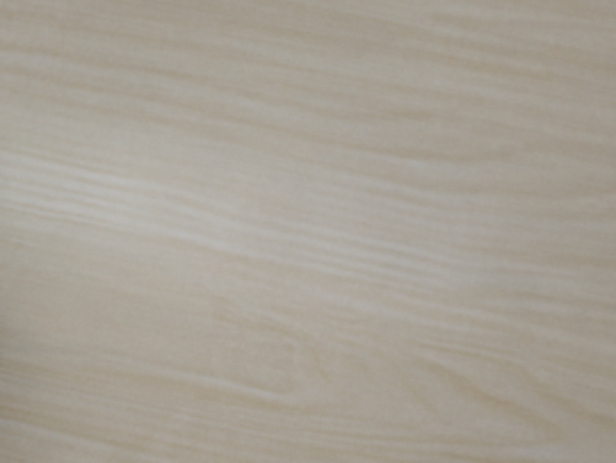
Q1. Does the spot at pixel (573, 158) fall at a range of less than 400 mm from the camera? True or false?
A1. True.

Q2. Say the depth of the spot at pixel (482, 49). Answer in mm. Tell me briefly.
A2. About 301 mm from the camera.

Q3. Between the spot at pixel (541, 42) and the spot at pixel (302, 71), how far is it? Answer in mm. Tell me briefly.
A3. Approximately 116 mm.

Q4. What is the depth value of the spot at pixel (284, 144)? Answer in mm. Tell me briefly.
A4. 283 mm or so.

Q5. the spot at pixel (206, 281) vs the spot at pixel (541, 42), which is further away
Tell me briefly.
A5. It's the spot at pixel (541, 42).

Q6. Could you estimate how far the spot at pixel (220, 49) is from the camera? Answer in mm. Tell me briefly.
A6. 293 mm or so.

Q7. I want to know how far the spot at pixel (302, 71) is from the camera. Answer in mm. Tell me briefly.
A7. Roughly 293 mm.

